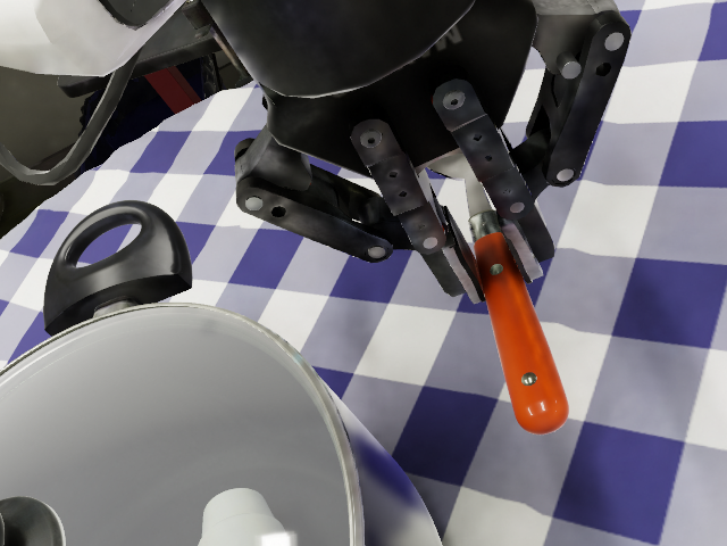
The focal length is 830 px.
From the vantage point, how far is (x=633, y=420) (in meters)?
0.346

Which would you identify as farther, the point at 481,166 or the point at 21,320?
the point at 21,320

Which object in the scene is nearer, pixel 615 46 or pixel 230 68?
pixel 615 46

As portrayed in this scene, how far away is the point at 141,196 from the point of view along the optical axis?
61.6 centimetres

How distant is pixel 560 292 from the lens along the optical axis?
0.399 meters

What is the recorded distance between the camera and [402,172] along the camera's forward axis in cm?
25.3

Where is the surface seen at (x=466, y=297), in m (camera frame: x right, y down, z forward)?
(0.052, 0.012, 0.422)

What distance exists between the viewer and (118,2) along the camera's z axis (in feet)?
0.470

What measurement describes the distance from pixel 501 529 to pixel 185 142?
1.331 ft

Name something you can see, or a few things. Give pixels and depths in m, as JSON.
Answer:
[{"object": "black pot", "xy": [168, 263], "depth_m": 0.375}]

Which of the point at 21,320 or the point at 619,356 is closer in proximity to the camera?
the point at 619,356

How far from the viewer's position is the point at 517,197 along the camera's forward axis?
27.4 cm

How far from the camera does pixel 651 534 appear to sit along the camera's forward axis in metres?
0.316

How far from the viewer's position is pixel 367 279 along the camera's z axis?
1.512 ft

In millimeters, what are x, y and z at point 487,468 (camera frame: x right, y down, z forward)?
(54, 85, 361)

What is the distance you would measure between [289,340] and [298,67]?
10.70 inches

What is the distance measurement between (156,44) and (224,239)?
11.38 inches

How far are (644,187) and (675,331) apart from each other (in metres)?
0.086
